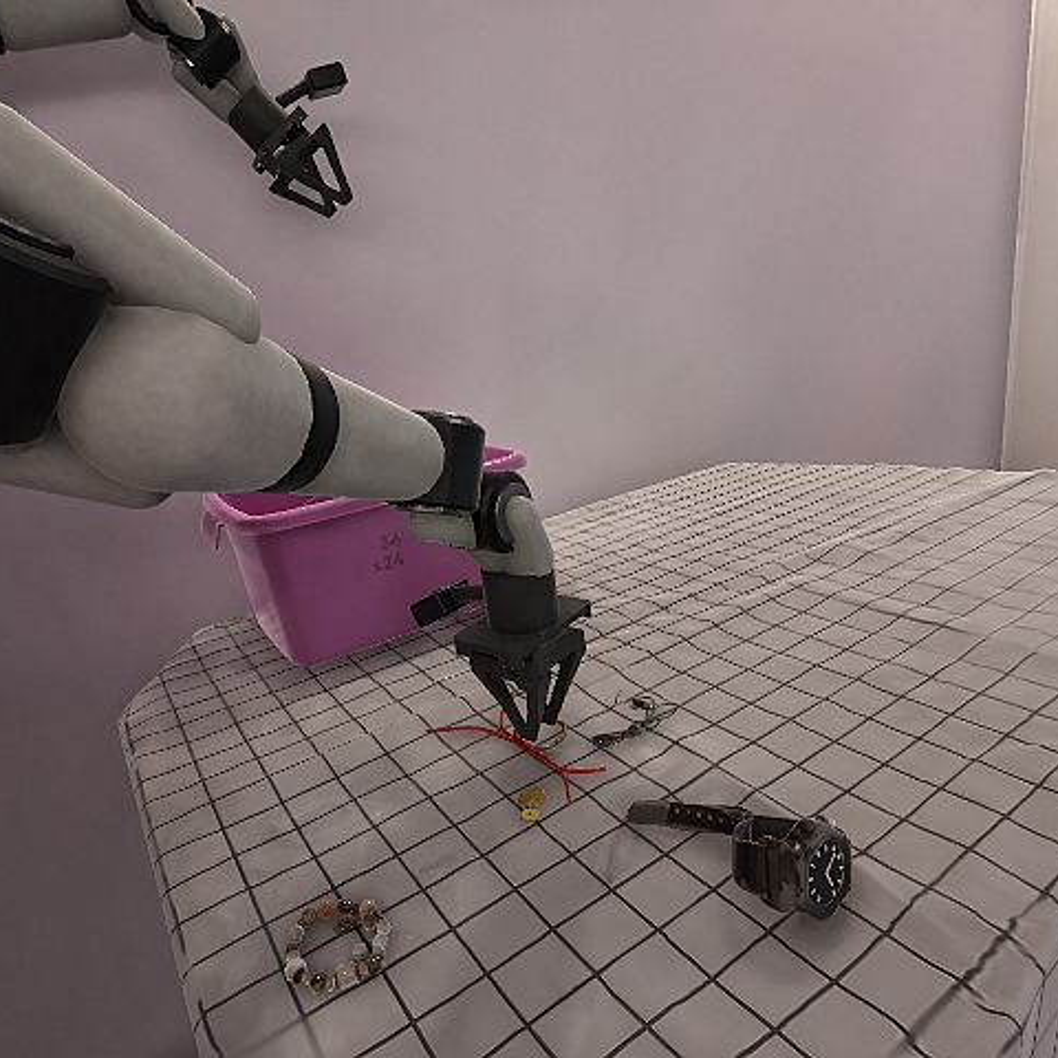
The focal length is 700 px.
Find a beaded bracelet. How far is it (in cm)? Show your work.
Position in the image: (349, 973)
Endpoints: (287, 946), (385, 946)
Size in pixels = 385 - 287 = 98 px
Actual size ≈ 6.0 cm
Depth = focal length · actual size / size in pixels = 700 · 6.0 / 98 = 42.9 cm
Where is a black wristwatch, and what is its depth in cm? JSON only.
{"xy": [792, 876], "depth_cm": 38.0}
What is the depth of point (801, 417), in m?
1.56
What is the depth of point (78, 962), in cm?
94.9
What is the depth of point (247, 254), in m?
0.92
